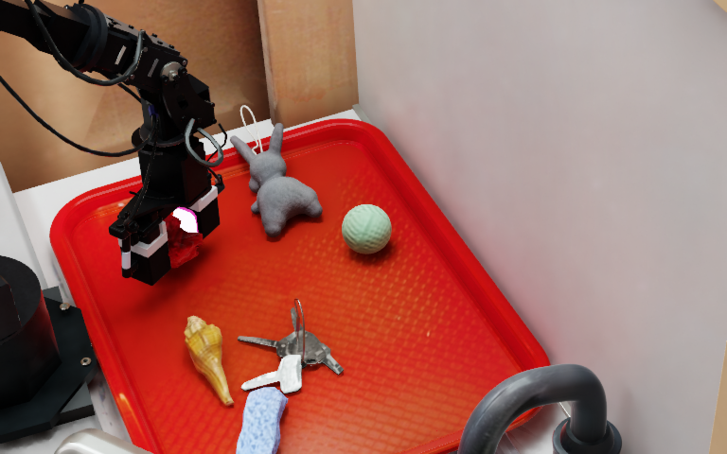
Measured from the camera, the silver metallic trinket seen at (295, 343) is 119.1 cm away.
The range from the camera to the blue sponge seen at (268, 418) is 110.7 cm.
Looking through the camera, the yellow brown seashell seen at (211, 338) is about 116.8 cm away.
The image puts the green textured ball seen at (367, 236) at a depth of 124.2 cm.
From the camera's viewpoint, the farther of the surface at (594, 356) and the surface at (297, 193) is the surface at (297, 193).
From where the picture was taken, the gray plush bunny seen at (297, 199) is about 129.2 cm away.
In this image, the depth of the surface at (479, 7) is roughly 107.5 cm.
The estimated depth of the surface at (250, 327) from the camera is 121.2 cm.
